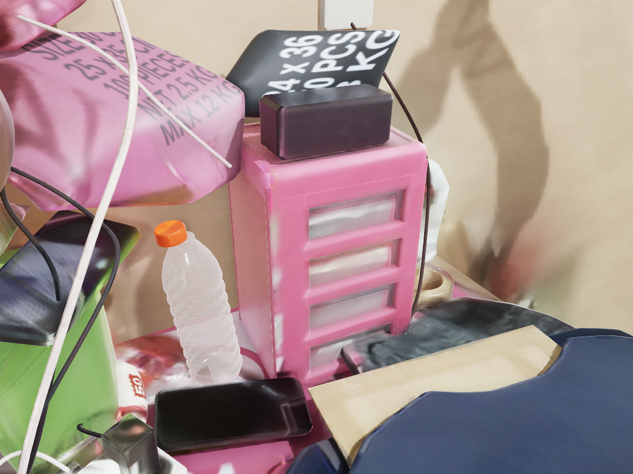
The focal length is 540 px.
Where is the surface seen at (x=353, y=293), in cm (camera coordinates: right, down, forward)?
(4.3, 6.5, 61.7)

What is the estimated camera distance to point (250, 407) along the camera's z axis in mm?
569

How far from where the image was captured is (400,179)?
555 mm

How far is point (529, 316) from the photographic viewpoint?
2.364 feet

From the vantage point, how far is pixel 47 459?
0.42 meters

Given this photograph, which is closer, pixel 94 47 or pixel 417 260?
pixel 94 47

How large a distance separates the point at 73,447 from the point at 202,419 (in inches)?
4.75

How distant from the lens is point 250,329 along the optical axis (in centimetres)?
69.1

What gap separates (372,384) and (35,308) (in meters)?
0.33

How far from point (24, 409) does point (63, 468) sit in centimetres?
6.4

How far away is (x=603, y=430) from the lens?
1.646 feet

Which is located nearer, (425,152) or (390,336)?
(425,152)

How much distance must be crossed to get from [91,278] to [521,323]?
53.1 centimetres

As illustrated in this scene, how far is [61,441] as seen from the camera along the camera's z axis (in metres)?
0.48

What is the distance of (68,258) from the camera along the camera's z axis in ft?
1.51

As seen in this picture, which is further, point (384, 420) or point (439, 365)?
point (439, 365)

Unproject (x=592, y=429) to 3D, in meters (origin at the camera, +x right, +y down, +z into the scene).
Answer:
(0.256, 0.178, 0.502)
